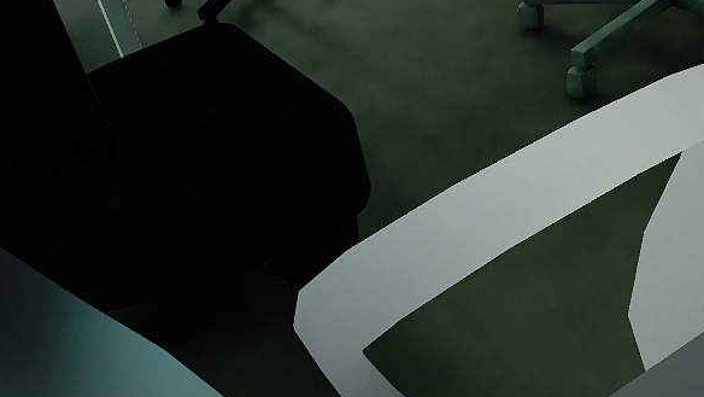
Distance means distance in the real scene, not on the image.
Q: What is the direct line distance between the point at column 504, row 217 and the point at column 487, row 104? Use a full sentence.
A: Measured point to point, the point at column 504, row 217 and the point at column 487, row 104 are 1280 mm apart.
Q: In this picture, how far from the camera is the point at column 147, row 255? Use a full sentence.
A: Measured from the camera, the point at column 147, row 255 is 1065 mm away.
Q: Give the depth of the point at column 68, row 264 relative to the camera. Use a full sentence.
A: The estimated depth of the point at column 68, row 264 from the camera is 1065 mm.
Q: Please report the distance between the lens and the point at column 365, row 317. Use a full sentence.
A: Seen from the camera, the point at column 365, row 317 lies at a depth of 328 mm.
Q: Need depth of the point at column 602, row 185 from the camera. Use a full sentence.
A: The z-distance from the camera to the point at column 602, row 185 is 364 mm.
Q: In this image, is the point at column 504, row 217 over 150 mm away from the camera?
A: yes
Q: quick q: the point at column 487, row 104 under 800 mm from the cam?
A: no
